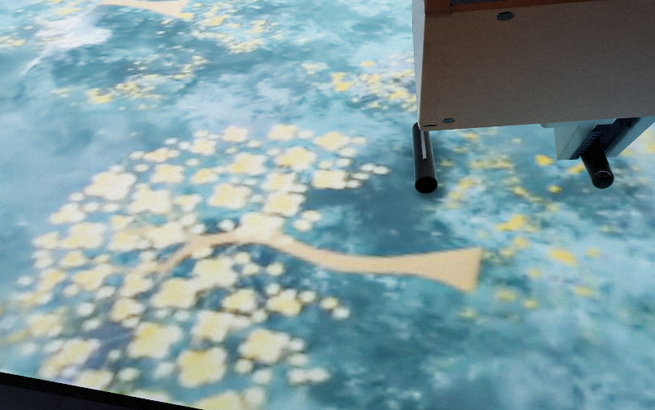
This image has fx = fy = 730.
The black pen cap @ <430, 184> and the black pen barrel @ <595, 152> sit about 4.1 inches from each other.
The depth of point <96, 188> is 16.9 inches.
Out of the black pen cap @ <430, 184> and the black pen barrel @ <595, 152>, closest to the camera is the black pen barrel.
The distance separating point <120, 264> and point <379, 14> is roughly 11.9 inches.
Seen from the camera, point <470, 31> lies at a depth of 7.2 inches.
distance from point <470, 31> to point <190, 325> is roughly 8.4 inches
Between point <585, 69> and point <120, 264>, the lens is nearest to point <585, 69>.
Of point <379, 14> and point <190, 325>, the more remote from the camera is point <379, 14>.
